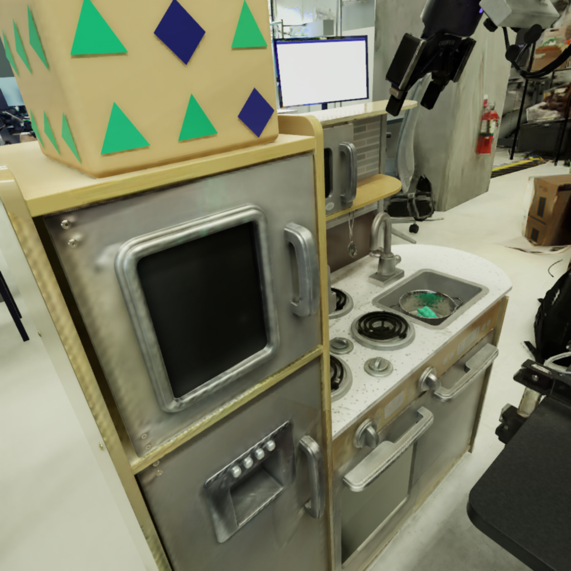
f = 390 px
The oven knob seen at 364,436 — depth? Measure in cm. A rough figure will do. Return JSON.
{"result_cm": 66}

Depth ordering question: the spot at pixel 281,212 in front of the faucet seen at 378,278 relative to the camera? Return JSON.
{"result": true}

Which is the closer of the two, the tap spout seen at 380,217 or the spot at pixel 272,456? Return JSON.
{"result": "spot at pixel 272,456"}

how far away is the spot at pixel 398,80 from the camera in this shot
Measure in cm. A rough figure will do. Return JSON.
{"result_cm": 53}

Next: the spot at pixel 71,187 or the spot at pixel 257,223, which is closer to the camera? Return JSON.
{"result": "spot at pixel 71,187"}

